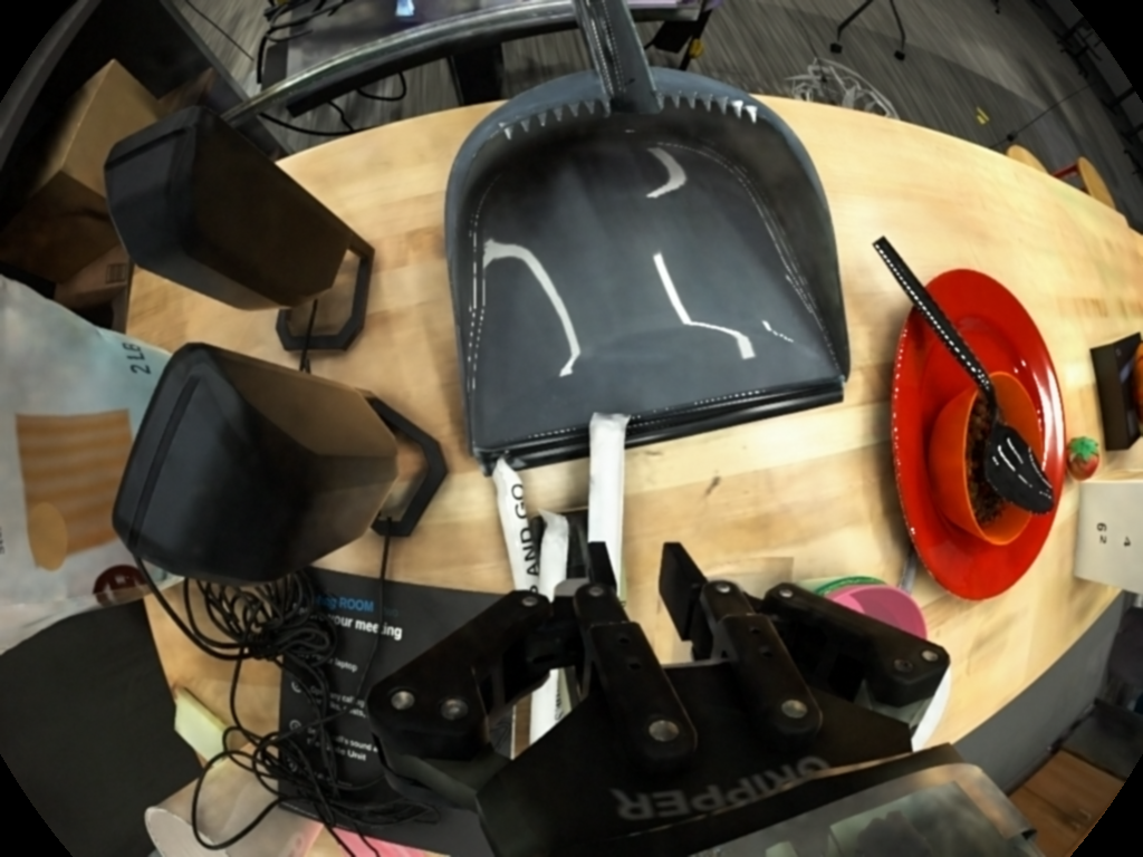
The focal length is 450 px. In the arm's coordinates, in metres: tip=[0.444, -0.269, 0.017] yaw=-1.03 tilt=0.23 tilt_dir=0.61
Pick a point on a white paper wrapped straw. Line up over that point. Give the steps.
White paper wrapped straw: at (598, 526)
Where the gripper would land: (614, 539)
Gap right in the picture ≈ -0.008 m
Gap up in the picture ≈ 0.007 m
Picture right, in the arm's axes = (cos(yaw), sin(yaw)) = (cos(-1.03), sin(-1.03)) = (0.515, -0.857)
Picture up, in the arm's axes = (-sin(yaw), cos(yaw)) = (0.857, 0.515)
Move = gap right × picture right + gap up × picture up = -0.008 × (0.515, -0.857) + 0.007 × (0.857, 0.515) = (0.002, 0.010) m
New position = tip + move = (0.444, -0.269) + (0.002, 0.010) = (0.446, -0.259) m
Distance to move = √(0.002² + 0.010²) = 0.010 m
Lined up before moving (within 0.02 m)? 0.010 < 0.02, so yes
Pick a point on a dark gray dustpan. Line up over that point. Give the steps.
Dark gray dustpan: at (568, 268)
Where the gripper would land: (614, 539)
Gap right in the picture ≈ -0.027 m
Gap up in the picture ≈ 0.149 m
Picture right, in the arm's axes = (cos(yaw), sin(yaw)) = (cos(-1.03), sin(-1.03)) = (0.515, -0.857)
Picture up, in the arm's axes = (-sin(yaw), cos(yaw)) = (0.857, 0.515)
Move = gap right × picture right + gap up × picture up = -0.027 × (0.515, -0.857) + 0.149 × (0.857, 0.515) = (0.114, 0.100) m
New position = tip + move = (0.444, -0.269) + (0.114, 0.100) = (0.558, -0.169) m
Distance to move = √(0.114² + 0.100²) = 0.152 m
Lined up before moving (within 0.02 m)? 0.152 ≥ 0.02, so no
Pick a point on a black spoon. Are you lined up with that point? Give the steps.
Black spoon: at (1024, 471)
Where the gripper would land: (614, 539)
Gap right in the picture ≈ 0.299 m
Gap up in the picture ≈ 0.034 m
Picture right, in the arm's axes = (cos(yaw), sin(yaw)) = (cos(-1.03), sin(-1.03)) = (0.515, -0.857)
Picture up, in the arm's axes = (-sin(yaw), cos(yaw)) = (0.857, 0.515)
Move = gap right × picture right + gap up × picture up = 0.299 × (0.515, -0.857) + 0.034 × (0.857, 0.515) = (0.183, -0.239) m
New position = tip + move = (0.444, -0.269) + (0.183, -0.239) = (0.627, -0.508) m
Distance to move = √(0.183² + (-0.239)²) = 0.301 m
Lined up (within 0.02 m)? 0.301 ≥ 0.02, so no
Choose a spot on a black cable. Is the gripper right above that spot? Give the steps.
Black cable: at (262, 644)
Where the gripper would land: (614, 539)
Gap right in the picture ≈ -0.193 m
Gap up in the picture ≈ -0.074 m
Picture right, in the arm's axes = (cos(yaw), sin(yaw)) = (cos(-1.03), sin(-1.03)) = (0.515, -0.857)
Picture up, in the arm's axes = (-sin(yaw), cos(yaw)) = (0.857, 0.515)
Move = gap right × picture right + gap up × picture up = -0.193 × (0.515, -0.857) + (-0.074) × (0.857, 0.515) = (-0.163, 0.127) m
New position = tip + move = (0.444, -0.269) + (-0.163, 0.127) = (0.281, -0.142) m
Distance to move = √((-0.163)² + 0.127²) = 0.207 m
Lined up (within 0.02 m)? 0.207 ≥ 0.02, so no
